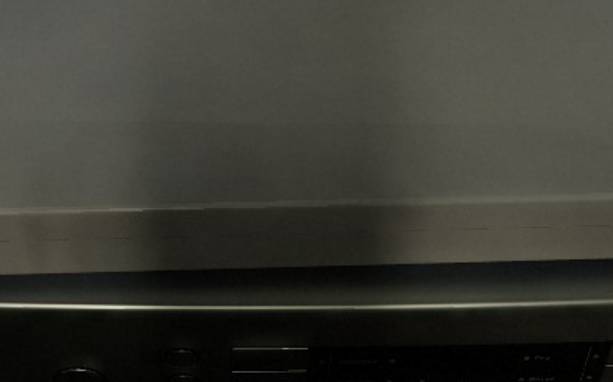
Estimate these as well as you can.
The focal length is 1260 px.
distance from the surface at (50, 312) to the surface at (254, 207) in metres? Tell me briefly.

approx 0.090m

The surface at (257, 347) is how far from the camera in metres? Tell me briefly.

Depth: 0.482m.

For the log: distance between the surface at (257, 347) and the surface at (548, 42) in metres? Tell me briefly.

It's about 0.162m.

how about the surface at (254, 207), is it farther than 0.9m from the camera

Nope.

Depth reading at the surface at (44, 236) in metres? Tell me briefly.

The camera is 0.438m from the surface at (44, 236).

